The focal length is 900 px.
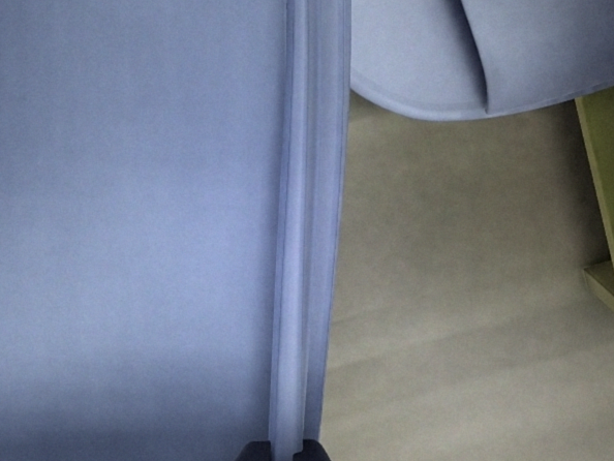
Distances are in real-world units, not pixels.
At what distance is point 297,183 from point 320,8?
24 millimetres

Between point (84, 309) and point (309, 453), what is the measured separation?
35 mm

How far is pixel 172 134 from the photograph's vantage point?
0.364 feet

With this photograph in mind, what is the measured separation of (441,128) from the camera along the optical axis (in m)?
0.370

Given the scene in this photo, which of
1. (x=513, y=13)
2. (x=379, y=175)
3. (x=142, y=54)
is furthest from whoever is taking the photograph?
(x=379, y=175)

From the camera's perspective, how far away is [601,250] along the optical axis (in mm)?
382

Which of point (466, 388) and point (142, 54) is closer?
point (142, 54)

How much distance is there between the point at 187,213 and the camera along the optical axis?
0.112 meters

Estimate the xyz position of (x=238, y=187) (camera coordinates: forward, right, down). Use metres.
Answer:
(0.111, -0.008, -0.005)

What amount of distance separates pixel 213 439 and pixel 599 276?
0.286 metres

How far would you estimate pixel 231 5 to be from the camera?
0.107 metres

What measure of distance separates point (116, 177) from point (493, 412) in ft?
1.042

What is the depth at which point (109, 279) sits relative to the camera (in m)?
0.114

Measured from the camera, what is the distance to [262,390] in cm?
11.3

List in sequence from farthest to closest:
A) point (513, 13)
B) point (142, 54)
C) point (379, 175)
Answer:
point (379, 175) → point (513, 13) → point (142, 54)

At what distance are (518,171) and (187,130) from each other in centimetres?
28.3

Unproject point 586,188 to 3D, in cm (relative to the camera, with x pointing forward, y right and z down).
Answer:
(37.6, 11.7, -1.7)

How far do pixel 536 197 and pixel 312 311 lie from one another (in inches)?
10.90

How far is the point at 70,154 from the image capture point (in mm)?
112

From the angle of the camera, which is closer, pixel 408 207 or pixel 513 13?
pixel 513 13

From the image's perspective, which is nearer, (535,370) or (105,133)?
(105,133)

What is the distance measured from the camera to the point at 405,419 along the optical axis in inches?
15.70

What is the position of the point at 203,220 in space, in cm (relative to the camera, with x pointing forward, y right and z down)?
(11.2, -1.3, -0.1)
